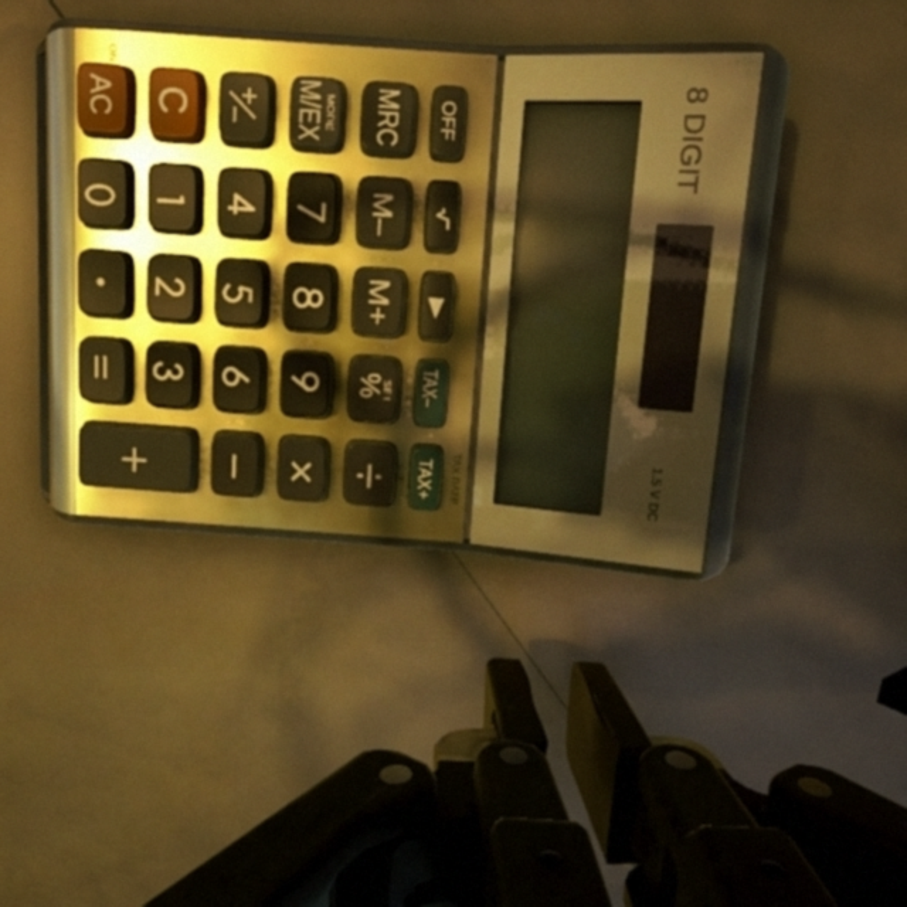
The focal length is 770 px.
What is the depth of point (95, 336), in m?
0.159
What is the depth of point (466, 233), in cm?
15.5
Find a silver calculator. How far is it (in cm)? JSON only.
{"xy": [335, 261], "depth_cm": 15.6}
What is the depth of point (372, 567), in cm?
18.1
